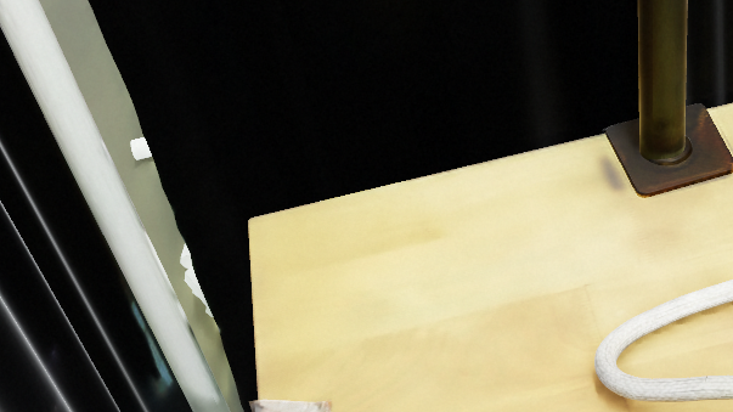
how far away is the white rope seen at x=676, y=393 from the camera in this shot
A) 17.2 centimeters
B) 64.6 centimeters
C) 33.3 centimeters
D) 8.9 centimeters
B

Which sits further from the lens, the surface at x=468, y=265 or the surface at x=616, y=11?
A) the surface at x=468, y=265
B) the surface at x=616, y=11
B

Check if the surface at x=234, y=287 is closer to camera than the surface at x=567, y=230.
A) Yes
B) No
B

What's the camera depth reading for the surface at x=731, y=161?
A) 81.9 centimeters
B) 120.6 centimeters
A

